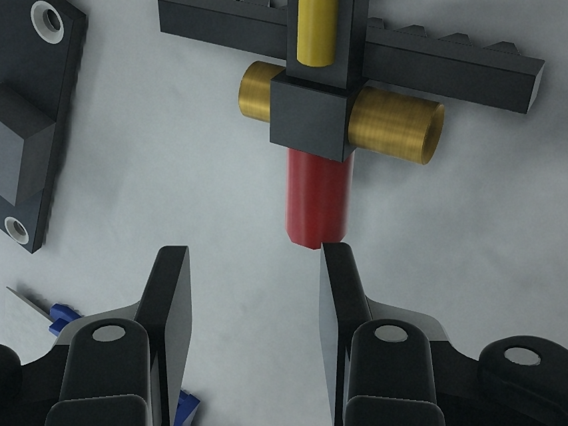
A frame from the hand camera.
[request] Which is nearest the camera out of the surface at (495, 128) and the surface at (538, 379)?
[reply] the surface at (538, 379)
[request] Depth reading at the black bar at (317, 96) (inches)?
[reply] roughly 6.1 inches
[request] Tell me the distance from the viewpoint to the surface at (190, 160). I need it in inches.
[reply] roughly 8.9 inches
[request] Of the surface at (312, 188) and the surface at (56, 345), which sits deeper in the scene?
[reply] the surface at (312, 188)
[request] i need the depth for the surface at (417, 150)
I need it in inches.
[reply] roughly 5.9 inches
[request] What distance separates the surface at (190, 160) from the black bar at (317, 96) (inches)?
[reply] roughly 3.3 inches
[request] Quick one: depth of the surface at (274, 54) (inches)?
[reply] roughly 6.7 inches
